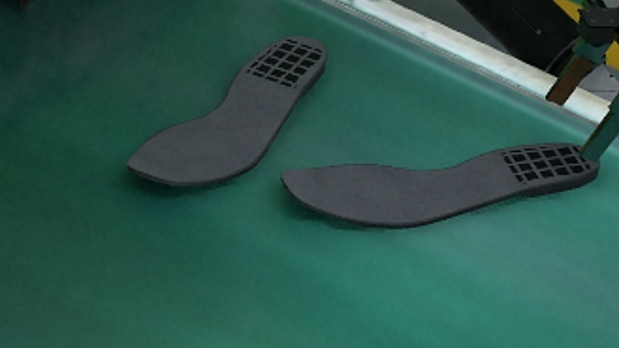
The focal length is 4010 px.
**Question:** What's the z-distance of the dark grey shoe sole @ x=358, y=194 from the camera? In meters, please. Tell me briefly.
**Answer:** Maybe 3.25 meters.

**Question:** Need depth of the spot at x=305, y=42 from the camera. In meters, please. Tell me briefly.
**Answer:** 3.43 meters, roughly.

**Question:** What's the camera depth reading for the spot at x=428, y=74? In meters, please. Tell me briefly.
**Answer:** Somewhere near 3.42 meters.

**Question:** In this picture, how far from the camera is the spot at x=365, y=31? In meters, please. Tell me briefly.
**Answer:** Estimated at 3.47 meters.

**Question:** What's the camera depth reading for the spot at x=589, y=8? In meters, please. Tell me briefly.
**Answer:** Maybe 3.23 meters.

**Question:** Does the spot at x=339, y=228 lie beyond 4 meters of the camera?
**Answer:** no

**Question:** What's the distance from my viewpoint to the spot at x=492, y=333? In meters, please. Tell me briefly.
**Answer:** It's 3.12 meters away.

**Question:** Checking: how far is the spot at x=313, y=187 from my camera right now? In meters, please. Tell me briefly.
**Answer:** The spot at x=313, y=187 sits about 3.24 meters away.

